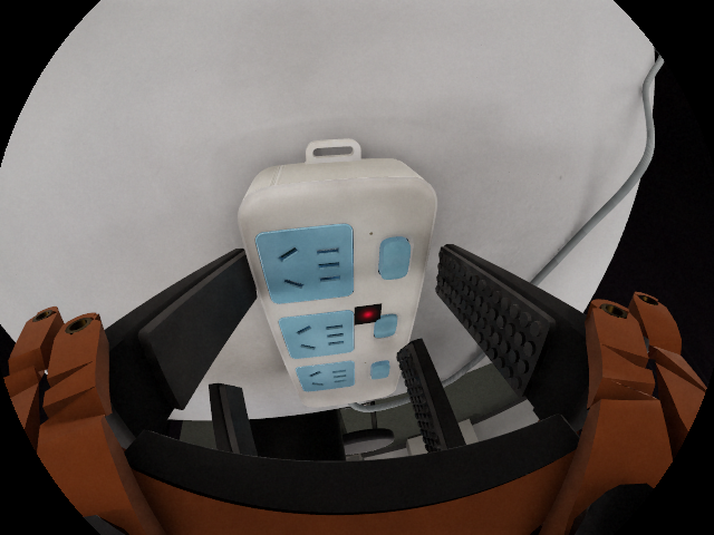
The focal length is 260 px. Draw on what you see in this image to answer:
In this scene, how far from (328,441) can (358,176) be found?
353 mm

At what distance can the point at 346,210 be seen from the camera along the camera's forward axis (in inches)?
3.20

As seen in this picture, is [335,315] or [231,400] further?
[335,315]

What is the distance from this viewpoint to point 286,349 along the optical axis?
0.392 ft

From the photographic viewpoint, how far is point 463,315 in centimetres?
7.5

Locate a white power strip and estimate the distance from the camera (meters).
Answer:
[329, 323], 0.113 meters

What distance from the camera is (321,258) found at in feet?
0.297

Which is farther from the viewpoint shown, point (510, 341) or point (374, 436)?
point (374, 436)

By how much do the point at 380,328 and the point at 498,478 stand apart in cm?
10.8

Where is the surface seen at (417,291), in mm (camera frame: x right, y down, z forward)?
(27, 11, 111)

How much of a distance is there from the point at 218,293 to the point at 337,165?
0.197 feet

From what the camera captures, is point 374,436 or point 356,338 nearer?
point 356,338

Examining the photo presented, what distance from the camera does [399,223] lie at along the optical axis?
8.8 centimetres

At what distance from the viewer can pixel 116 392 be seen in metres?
0.025

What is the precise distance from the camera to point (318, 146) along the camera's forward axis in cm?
8.8

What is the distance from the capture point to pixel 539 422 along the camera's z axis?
0.018m

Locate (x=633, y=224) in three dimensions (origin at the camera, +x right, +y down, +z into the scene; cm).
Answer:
(101.8, -15.8, 53.2)

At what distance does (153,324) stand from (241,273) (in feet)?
0.153
